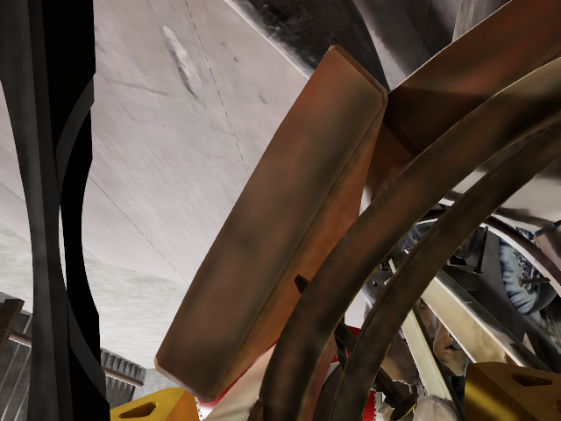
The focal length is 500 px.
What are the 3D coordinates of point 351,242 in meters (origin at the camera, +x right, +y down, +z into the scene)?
(0.009, 0.004, 0.063)

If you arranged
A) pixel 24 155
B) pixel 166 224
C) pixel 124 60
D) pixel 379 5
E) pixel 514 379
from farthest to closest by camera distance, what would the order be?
pixel 166 224, pixel 124 60, pixel 379 5, pixel 514 379, pixel 24 155

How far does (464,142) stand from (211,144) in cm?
81.4

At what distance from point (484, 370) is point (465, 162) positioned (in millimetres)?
48

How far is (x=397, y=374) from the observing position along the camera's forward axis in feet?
2.209

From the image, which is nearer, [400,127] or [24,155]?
[24,155]

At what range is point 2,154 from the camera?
120.1cm

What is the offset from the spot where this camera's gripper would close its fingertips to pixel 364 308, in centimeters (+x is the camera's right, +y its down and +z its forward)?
(24.0, 25.4, 139.4)

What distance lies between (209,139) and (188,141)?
49 mm

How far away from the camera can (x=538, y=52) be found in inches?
2.47

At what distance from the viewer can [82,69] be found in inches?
0.64

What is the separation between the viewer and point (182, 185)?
1.053m

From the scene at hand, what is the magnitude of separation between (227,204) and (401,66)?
59.0cm

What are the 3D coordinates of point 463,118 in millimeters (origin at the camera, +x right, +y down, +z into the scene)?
(23, -11, 62)

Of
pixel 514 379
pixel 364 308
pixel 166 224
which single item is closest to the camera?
pixel 514 379

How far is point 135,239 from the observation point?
5.029 ft

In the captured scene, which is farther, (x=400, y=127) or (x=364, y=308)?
(x=364, y=308)

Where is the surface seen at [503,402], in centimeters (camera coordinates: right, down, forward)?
(3.7, 3.2, 8.2)

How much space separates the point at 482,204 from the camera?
0.063 meters

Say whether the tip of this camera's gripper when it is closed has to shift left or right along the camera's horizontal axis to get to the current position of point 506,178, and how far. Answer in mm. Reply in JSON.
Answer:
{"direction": "right", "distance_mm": 18}

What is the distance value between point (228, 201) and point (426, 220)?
2.751 ft

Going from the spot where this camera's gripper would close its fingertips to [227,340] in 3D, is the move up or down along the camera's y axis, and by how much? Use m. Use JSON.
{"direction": "up", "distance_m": 0.023}

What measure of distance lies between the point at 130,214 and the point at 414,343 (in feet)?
2.991

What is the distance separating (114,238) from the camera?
159.5cm

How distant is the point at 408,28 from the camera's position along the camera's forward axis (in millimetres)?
515

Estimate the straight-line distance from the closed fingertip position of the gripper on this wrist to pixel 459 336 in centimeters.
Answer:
44.5

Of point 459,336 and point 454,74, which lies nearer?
point 454,74
